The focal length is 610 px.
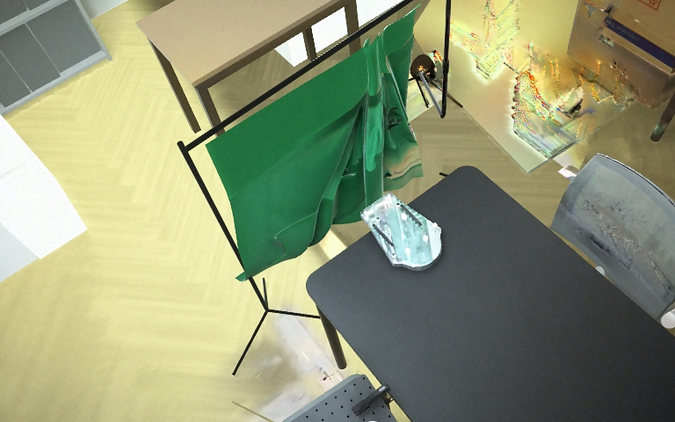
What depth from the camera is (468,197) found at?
1924mm

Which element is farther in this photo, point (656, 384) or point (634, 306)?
point (634, 306)

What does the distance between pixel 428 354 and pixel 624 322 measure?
53.9cm

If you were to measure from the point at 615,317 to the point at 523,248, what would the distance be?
311 millimetres

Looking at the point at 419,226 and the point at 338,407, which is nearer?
the point at 338,407

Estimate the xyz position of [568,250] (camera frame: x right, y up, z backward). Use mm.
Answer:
(678, -115, -1788)

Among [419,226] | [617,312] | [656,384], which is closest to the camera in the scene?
[656,384]

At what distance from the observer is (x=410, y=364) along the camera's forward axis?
165.8 cm

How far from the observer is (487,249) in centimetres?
181.9

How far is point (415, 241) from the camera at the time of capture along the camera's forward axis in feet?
6.024

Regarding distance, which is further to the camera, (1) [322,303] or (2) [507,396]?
(1) [322,303]

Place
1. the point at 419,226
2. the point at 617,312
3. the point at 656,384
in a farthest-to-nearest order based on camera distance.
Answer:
the point at 419,226 → the point at 617,312 → the point at 656,384

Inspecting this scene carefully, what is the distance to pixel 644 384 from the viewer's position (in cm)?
156.2

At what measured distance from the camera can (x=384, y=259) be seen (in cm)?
183.8

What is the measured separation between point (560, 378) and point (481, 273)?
35.5 centimetres

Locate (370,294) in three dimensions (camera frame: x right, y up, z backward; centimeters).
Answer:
(9.7, -24.6, -178.2)

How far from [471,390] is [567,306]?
1.205 ft

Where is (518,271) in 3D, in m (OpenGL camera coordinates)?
(0.526, -0.175, -1.770)

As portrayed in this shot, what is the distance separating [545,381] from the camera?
1.594 meters

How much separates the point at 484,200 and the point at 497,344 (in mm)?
468

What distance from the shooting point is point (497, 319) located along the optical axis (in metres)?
1.699

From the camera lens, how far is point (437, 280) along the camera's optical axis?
178.2 cm

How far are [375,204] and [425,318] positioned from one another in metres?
0.404
